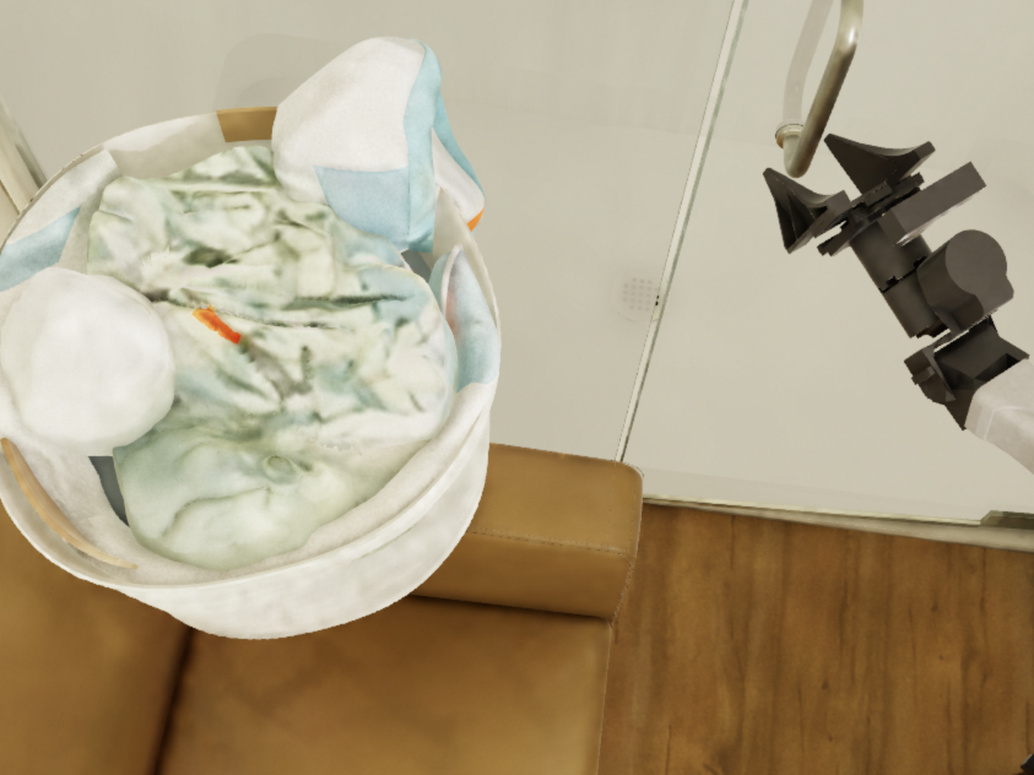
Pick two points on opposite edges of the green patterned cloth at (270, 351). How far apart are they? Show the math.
Actual size ≈ 31.7 cm
Edges: (219, 153), (316, 529)
Size in the image = √((316 − 219)² + (529 − 153)²) = 388 px
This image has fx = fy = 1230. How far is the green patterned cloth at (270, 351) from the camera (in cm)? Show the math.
Depth = focal length × actual size ÷ size in the image = 1230 × 31.7 ÷ 388 = 100.5 cm
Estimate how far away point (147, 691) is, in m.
1.372
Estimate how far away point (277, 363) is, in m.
0.955
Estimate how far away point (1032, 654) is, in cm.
207.4
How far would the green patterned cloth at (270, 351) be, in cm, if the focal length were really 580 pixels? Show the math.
Depth = focal length × actual size ÷ size in the image = 580 × 31.7 ÷ 388 = 47.4 cm
